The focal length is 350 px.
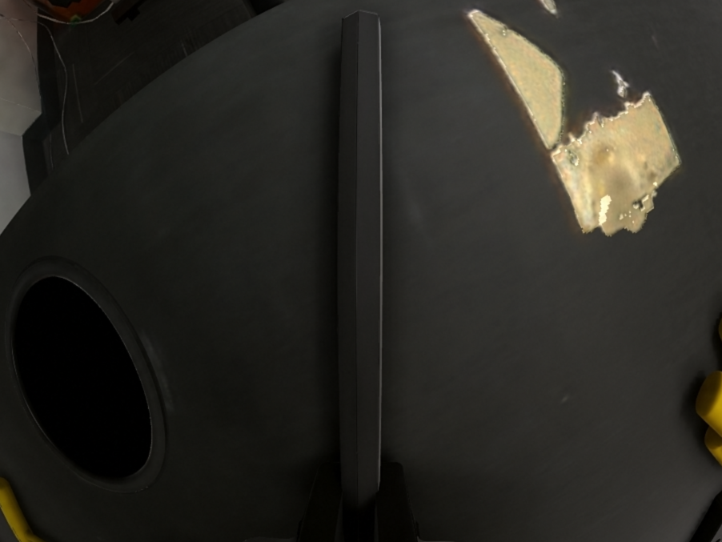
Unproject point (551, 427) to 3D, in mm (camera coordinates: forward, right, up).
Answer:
(79, 52, -43)

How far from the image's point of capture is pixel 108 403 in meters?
0.116

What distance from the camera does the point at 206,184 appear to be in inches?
2.96

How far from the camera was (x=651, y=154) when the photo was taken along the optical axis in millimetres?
71

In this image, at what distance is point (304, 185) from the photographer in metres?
0.075

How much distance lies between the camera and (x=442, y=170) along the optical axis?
0.241ft

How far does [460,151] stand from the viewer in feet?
0.240

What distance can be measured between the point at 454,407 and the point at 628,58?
0.114 m

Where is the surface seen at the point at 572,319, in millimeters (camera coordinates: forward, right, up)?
(76, 53, -13)

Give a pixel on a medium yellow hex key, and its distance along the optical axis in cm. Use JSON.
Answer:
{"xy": [715, 395], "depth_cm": 6.4}

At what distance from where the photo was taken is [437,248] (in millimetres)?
75

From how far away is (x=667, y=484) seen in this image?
0.081 m

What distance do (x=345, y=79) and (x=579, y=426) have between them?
0.106m

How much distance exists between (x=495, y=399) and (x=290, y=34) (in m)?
0.105

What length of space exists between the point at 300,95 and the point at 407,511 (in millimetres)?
92
